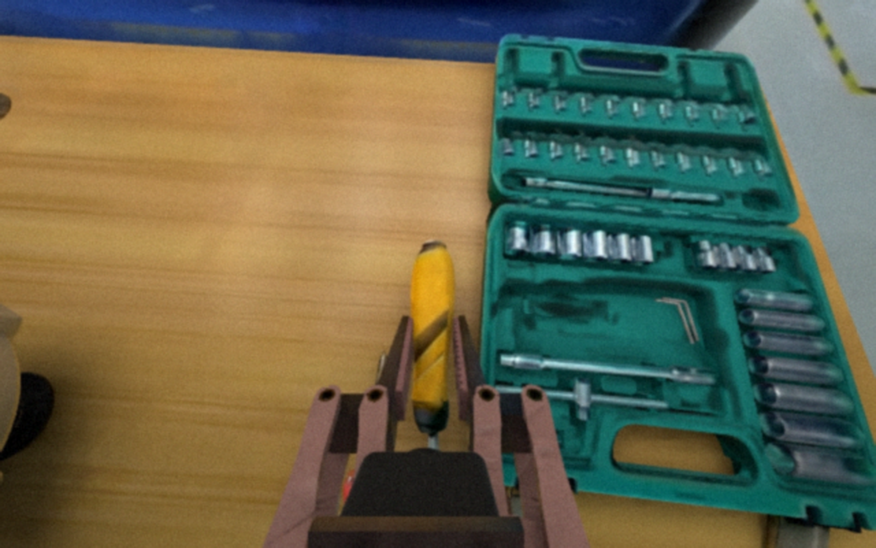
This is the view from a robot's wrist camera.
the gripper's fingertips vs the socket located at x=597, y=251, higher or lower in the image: lower
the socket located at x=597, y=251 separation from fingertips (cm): 13.8
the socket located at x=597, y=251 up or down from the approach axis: up
